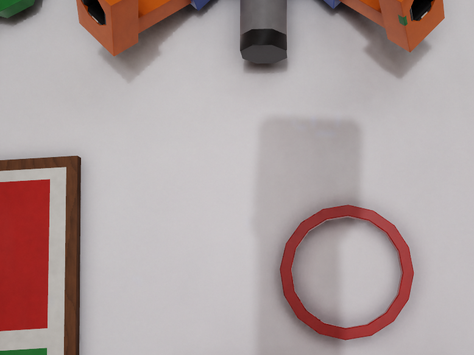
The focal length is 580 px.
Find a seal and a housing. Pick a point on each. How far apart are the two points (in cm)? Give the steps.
Seal: pixel (287, 271), depth ≈ 24.5 cm
Housing: pixel (150, 0), depth ≈ 24.6 cm
Difference across the image ≈ 12.9 cm
Depth difference = 24.6 - 24.5 = 0.1 cm
Total distance = √(difference across the image² + depth difference²) = √(12.9² + 0.1²) = 12.9 cm
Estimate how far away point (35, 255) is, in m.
0.248
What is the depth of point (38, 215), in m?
0.251
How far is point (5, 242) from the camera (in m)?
0.249
